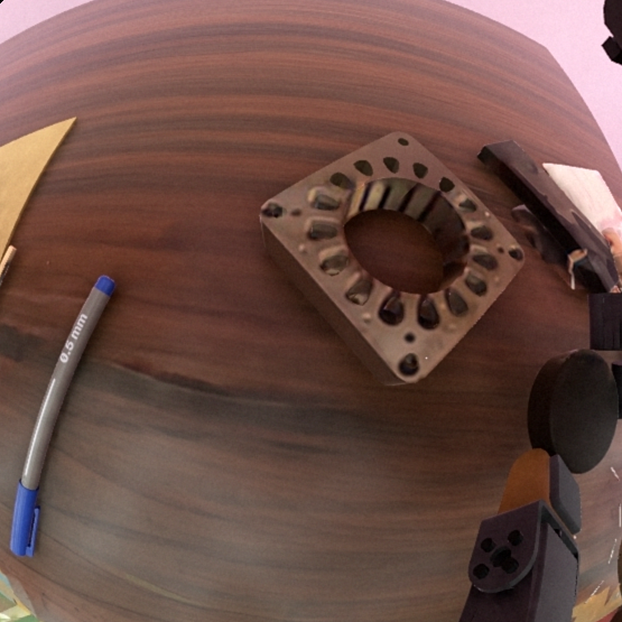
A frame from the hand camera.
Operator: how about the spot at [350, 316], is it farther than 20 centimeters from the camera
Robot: nope
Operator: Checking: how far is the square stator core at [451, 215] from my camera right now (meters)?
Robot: I'd estimate 0.108 meters.
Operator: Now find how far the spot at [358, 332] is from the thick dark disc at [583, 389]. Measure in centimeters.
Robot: That's roughly 8.6 centimeters.
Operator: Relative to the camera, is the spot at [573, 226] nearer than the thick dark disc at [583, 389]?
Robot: nope
